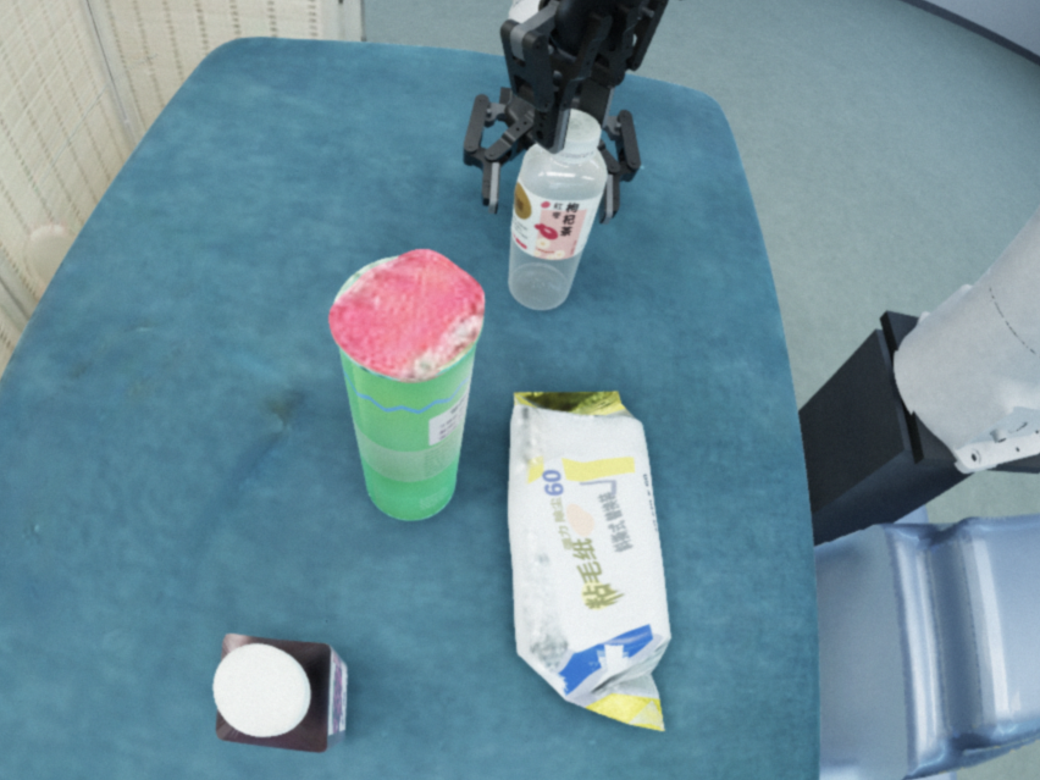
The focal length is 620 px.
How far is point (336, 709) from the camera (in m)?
0.283
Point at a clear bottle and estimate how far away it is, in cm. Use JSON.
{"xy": [573, 186], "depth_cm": 41.6}
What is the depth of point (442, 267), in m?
0.291
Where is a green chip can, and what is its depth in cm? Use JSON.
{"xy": [411, 451], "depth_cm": 32.6}
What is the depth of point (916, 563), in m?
0.469
